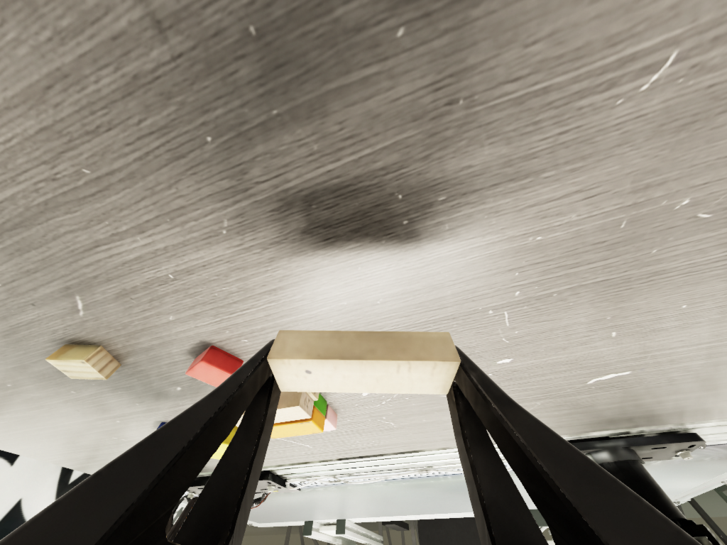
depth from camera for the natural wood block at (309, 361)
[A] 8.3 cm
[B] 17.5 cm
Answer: A
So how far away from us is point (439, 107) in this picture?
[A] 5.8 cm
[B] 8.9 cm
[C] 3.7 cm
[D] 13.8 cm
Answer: B
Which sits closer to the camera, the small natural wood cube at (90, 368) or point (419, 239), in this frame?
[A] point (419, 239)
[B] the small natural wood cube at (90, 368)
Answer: A
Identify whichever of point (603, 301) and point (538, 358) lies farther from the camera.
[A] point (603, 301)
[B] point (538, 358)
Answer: B
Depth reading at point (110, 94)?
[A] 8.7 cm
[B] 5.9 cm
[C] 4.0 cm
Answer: A
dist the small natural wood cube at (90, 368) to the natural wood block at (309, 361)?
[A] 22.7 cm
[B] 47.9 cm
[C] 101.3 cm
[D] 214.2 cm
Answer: A
